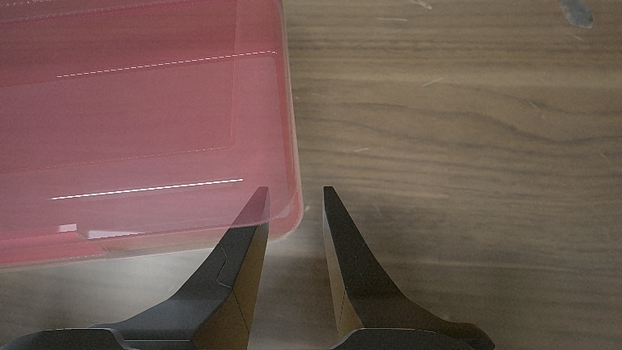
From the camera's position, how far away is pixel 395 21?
19.8 cm

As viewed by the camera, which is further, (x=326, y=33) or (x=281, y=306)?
(x=326, y=33)

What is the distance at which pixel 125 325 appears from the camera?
73 millimetres

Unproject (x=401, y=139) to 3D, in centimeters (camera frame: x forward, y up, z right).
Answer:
(18.8, 2.1, 5.3)

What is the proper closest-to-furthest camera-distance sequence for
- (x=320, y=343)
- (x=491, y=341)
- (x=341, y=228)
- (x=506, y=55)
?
(x=491, y=341), (x=341, y=228), (x=320, y=343), (x=506, y=55)

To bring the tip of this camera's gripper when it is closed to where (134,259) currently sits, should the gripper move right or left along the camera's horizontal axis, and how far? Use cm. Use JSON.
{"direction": "left", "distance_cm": 9.5}

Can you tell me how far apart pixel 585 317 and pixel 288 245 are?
0.16 meters

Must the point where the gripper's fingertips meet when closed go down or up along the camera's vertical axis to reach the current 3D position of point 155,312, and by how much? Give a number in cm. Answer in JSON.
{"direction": "down", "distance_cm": 2.6}

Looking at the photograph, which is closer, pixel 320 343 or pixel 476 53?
pixel 320 343

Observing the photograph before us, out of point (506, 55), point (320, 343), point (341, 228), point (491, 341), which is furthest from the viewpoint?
point (506, 55)

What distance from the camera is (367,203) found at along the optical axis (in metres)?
0.18

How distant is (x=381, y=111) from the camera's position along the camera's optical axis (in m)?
0.19

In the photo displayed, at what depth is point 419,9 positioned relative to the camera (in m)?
0.20

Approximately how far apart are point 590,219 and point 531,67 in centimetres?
9.3

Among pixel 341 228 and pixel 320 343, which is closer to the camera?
pixel 341 228

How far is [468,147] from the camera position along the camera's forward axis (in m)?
0.19

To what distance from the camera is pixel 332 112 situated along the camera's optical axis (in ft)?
0.63

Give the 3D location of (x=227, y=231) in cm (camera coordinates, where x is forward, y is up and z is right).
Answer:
(11.1, -2.0, -2.9)

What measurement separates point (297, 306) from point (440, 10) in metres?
0.20

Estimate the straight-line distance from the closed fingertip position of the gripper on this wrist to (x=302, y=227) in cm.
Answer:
4.8

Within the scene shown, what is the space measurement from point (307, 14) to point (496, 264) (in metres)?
0.18

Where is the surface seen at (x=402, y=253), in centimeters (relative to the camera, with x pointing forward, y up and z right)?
(17.8, -4.4, 5.1)

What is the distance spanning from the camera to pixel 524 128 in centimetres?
18.6

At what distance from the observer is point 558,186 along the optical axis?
181mm

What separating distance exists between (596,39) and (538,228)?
122 millimetres

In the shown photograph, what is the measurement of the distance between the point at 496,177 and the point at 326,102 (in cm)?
10.7

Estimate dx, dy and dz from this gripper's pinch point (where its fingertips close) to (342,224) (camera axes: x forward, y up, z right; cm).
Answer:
(-2.5, -0.9, 1.8)
